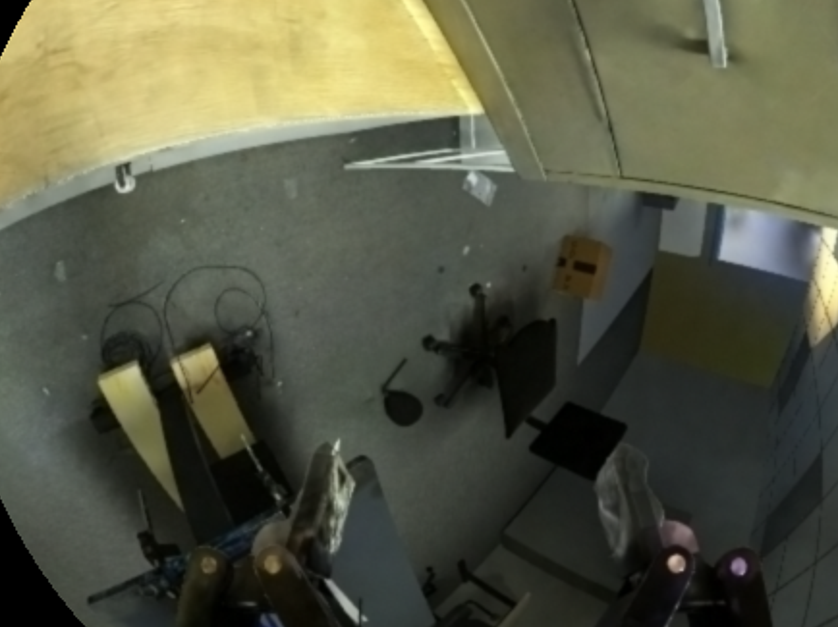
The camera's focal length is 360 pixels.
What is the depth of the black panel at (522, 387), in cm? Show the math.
Real span ≈ 54.9 cm
Opposite edges: (504, 426), (555, 322)
Apparent span = √((555 − 504)² + (426 − 322)²) = 116 px
Distance from the camera = focal length × real span ÷ apparent span = 360 × 54.9 ÷ 116 = 170.4 cm
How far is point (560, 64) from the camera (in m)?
0.242
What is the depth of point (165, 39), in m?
0.115
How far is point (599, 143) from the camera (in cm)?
29.4
